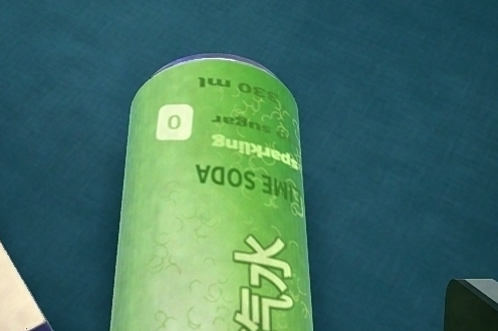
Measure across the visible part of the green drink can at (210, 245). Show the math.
True size ≈ 5.3 cm
Endpoints: (117, 245), (306, 245)
Apparent size = 306 - 117 = 189 px
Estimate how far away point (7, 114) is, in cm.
26.4
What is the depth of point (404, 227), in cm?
23.8
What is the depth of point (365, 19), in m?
0.290
